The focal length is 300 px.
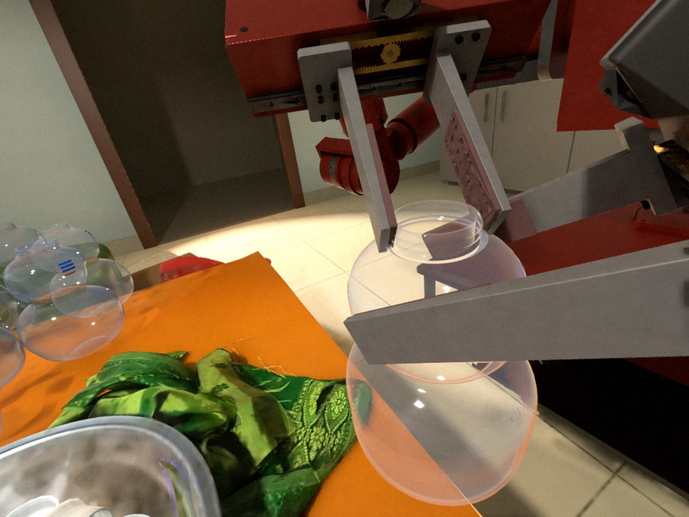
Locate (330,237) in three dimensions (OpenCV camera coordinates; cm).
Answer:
(-7.2, -10.2, 146.8)

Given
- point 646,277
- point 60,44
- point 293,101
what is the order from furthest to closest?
point 60,44
point 293,101
point 646,277

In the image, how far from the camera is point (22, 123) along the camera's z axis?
1.32 m

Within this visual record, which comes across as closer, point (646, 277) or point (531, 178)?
point (646, 277)

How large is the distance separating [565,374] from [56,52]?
2091mm

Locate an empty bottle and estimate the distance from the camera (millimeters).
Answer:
[93,310], 362 millimeters

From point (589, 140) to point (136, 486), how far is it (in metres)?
1.73

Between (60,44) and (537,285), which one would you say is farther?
(60,44)

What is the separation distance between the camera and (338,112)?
17.0 cm

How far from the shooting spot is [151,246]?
66.90 inches

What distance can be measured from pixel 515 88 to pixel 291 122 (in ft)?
4.08

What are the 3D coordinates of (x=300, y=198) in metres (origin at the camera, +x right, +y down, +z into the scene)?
(-0.304, -0.410, 2.036)

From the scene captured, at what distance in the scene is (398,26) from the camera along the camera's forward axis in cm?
14.7

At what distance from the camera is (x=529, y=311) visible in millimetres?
70

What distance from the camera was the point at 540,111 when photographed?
1.39 meters

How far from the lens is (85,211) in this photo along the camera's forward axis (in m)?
1.52

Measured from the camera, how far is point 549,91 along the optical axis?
4.375ft

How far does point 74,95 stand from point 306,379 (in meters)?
1.82
